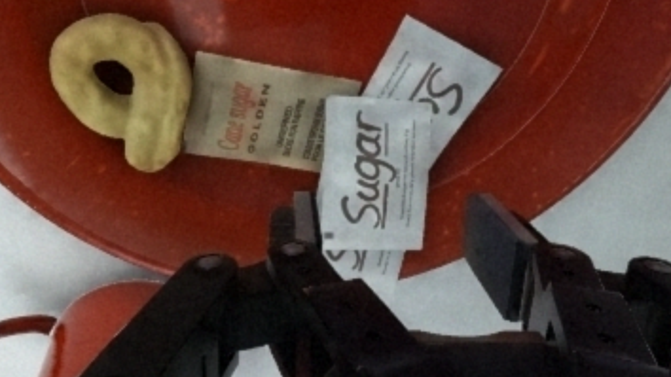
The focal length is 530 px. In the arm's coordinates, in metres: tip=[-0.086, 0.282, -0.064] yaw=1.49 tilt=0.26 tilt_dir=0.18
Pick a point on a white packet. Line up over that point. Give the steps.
White packet: at (359, 207)
Where the gripper would land: (362, 160)
Error right in the image ≈ -0.002 m
Error up in the image ≈ -0.018 m
Image right, in the arm's axes = (cos(yaw), sin(yaw)) = (cos(1.49), sin(1.49)) = (0.081, 0.997)
Image up, in the arm's axes = (-sin(yaw), cos(yaw)) = (-0.997, 0.081)
Move = error right × image right + error up × image up = -0.002 × (0.081, 0.997) + (-0.018) × (-0.997, 0.081) = (0.018, -0.003) m
Target = tip + move = (-0.086, 0.282) + (0.018, -0.003) = (-0.068, 0.279) m
Length of the move = √(0.018² + (-0.003)²) = 0.018 m
Lined up before moving (within 0.02 m)? 0.018 < 0.02, so yes
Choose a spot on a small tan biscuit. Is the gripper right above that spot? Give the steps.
Small tan biscuit: at (160, 74)
Where the gripper would land: (362, 160)
Error right in the image ≈ -0.070 m
Error up in the image ≈ 0.038 m
Image right, in the arm's axes = (cos(yaw), sin(yaw)) = (cos(1.49), sin(1.49)) = (0.081, 0.997)
Image up, in the arm's axes = (-sin(yaw), cos(yaw)) = (-0.997, 0.081)
Move = error right × image right + error up × image up = -0.070 × (0.081, 0.997) + 0.038 × (-0.997, 0.081) = (-0.044, -0.067) m
Target = tip + move = (-0.086, 0.282) + (-0.044, -0.067) = (-0.130, 0.215) m
Length of the move = √((-0.044)² + (-0.067)²) = 0.080 m
Lined up (within 0.02 m)? 0.080 ≥ 0.02, so no
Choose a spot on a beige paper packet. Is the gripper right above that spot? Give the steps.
Beige paper packet: at (264, 107)
Where the gripper would land: (362, 160)
Error right in the image ≈ -0.037 m
Error up in the image ≈ 0.018 m
Image right, in the arm's axes = (cos(yaw), sin(yaw)) = (cos(1.49), sin(1.49)) = (0.081, 0.997)
Image up, in the arm's axes = (-sin(yaw), cos(yaw)) = (-0.997, 0.081)
Move = error right × image right + error up × image up = -0.037 × (0.081, 0.997) + 0.018 × (-0.997, 0.081) = (-0.021, -0.035) m
Target = tip + move = (-0.086, 0.282) + (-0.021, -0.035) = (-0.107, 0.247) m
Length of the move = √((-0.021)² + (-0.035)²) = 0.041 m
Lined up (within 0.02 m)? 0.041 ≥ 0.02, so no
